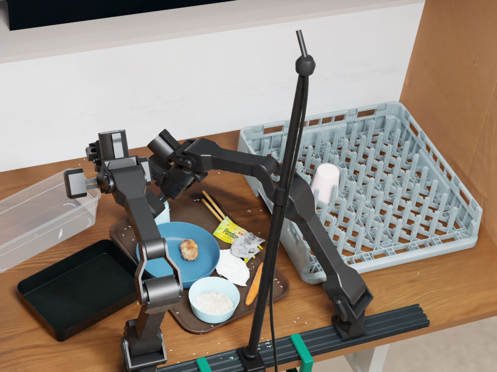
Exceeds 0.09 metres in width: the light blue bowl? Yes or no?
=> Yes
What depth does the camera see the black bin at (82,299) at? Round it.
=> About 2.6 metres from the camera.
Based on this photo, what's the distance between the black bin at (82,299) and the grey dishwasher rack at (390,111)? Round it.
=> Somewhere around 1.1 metres.
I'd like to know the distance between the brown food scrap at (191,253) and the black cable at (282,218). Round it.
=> I get 0.6 metres.
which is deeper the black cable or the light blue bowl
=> The light blue bowl is the farther one.
